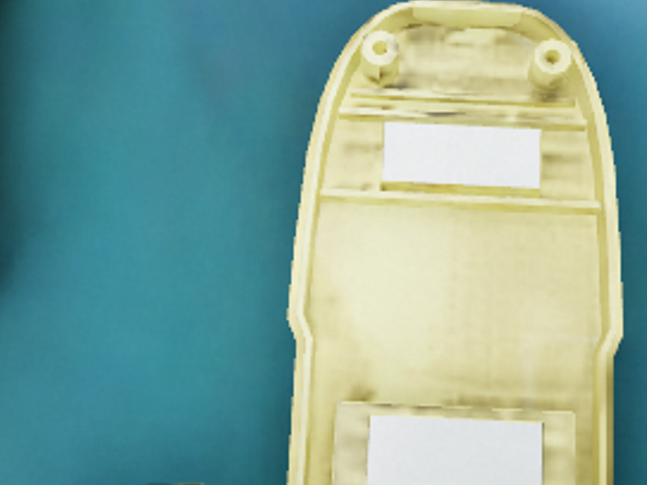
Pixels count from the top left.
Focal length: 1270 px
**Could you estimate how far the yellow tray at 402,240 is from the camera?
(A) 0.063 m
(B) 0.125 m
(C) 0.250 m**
B

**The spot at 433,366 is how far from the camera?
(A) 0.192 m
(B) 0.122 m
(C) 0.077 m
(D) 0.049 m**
B

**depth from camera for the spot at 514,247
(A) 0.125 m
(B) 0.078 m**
A

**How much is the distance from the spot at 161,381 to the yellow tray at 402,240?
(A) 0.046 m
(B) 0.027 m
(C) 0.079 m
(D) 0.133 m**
B

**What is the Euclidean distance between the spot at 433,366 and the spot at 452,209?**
0.016 m

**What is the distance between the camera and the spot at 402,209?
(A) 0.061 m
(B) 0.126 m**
B

